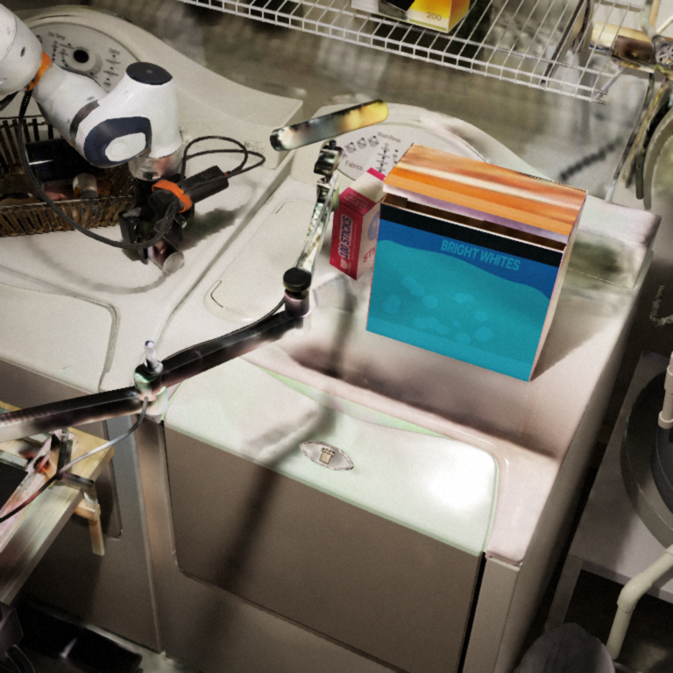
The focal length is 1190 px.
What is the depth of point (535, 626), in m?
2.627
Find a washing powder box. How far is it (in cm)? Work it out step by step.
Position in the image: (461, 262)
Endpoints: (439, 353), (491, 164)
Apparent span = √((491 - 439)² + (353 - 164)²) = 196 px
Physical span ≈ 31.4 cm
Depth = focal length · physical span / apparent span = 1190 · 31.4 / 196 = 190.6 cm
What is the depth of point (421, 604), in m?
1.931
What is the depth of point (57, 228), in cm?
208.8
